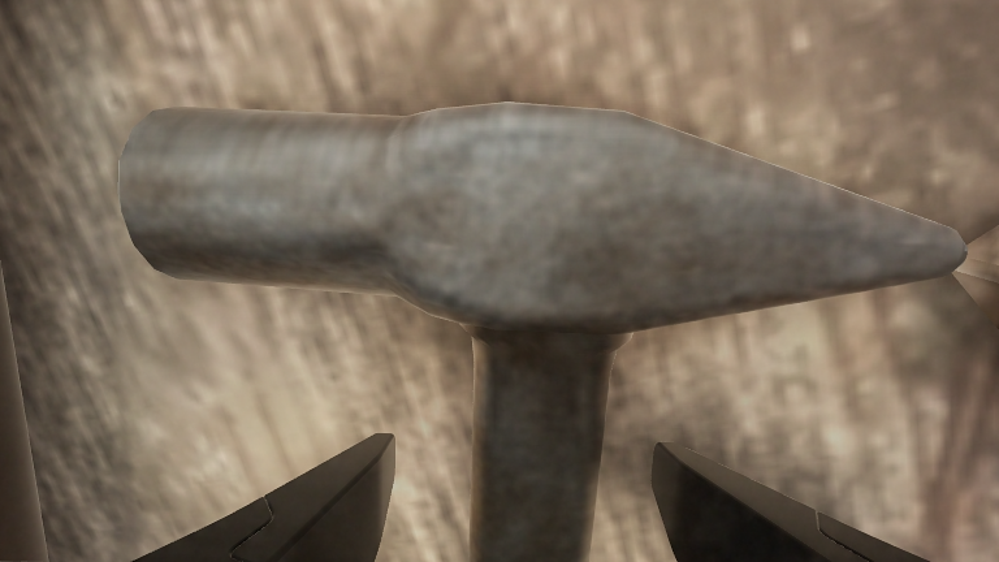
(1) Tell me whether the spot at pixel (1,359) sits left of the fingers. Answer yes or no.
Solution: Yes
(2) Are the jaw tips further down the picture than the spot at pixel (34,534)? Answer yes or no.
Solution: No.
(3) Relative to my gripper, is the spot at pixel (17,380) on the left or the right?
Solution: Left, I think.
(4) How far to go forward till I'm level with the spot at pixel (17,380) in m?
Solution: Roughly 0.029 m.
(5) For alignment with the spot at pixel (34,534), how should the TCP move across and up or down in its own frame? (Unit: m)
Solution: It's 0.136 m to the left and 0.037 m down.
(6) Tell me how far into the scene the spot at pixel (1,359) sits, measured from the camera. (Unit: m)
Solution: 0.123 m or so.
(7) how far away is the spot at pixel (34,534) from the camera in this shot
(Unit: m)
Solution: It's about 0.138 m away.
